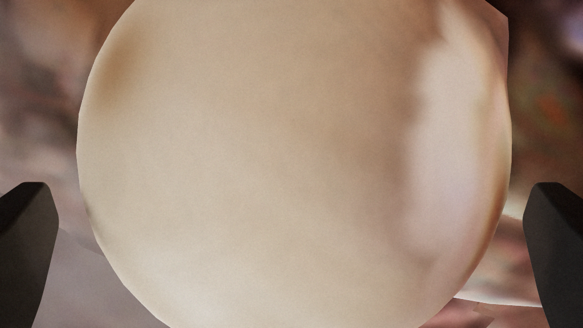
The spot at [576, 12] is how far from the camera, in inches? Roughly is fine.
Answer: 5 in or so.
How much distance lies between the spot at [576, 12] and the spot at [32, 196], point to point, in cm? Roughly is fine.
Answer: I get 12 cm.
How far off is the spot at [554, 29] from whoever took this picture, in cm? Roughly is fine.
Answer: Looks like 13 cm.
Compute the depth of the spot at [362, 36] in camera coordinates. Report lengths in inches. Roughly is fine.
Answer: It's roughly 3 in from the lens.
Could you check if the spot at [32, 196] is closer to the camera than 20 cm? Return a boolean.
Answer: true
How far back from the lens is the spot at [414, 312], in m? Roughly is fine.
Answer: That's 0.10 m.
